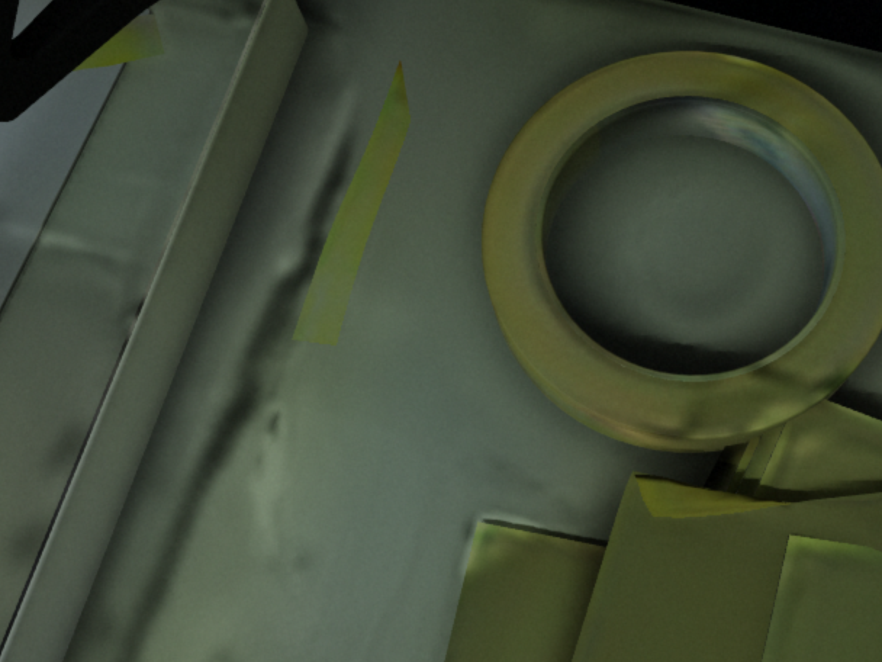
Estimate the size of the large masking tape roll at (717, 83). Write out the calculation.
Physical span: about 10.8 cm
Edge pixels: (506, 342), (872, 152)
Apparent span = sqrt((872 - 506)^2 + (342 - 152)^2) = 412 px
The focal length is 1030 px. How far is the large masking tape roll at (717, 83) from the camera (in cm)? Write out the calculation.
Depth = focal length * physical span / apparent span = 1030 * 10.8 / 412 = 27.0 cm
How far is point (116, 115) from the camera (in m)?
0.271
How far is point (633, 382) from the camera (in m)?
0.254
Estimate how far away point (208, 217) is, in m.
0.276
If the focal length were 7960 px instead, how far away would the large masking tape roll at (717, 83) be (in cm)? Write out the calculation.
Depth = focal length * physical span / apparent span = 7960 * 10.8 / 412 = 208.7 cm
